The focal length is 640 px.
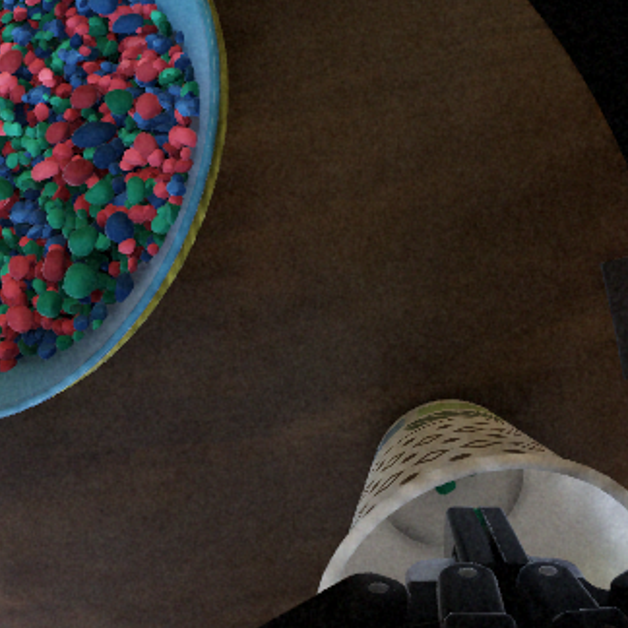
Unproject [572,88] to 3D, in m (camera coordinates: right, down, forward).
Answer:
(0.094, -0.090, 0.220)

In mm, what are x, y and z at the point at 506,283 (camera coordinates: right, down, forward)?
(71, -13, 230)

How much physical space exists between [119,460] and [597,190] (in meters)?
0.217

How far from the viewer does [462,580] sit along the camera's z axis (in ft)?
0.364

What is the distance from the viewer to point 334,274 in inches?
9.27

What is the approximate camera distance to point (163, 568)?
10.00 inches

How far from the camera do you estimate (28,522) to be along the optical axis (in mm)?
258

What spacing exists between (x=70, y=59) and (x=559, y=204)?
0.178 meters

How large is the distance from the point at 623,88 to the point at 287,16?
122.3cm

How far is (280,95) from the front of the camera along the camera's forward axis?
23.1cm

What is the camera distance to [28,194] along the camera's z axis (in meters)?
0.197

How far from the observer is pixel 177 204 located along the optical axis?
17.6cm

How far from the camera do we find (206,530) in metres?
0.250

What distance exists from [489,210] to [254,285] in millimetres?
91

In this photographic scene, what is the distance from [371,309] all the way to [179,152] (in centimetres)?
9.3

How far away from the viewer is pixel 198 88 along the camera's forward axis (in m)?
0.176

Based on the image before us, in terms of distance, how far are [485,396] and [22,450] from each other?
19.6 centimetres

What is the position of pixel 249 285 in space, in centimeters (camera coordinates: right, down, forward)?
(-2.4, -1.1, 23.9)
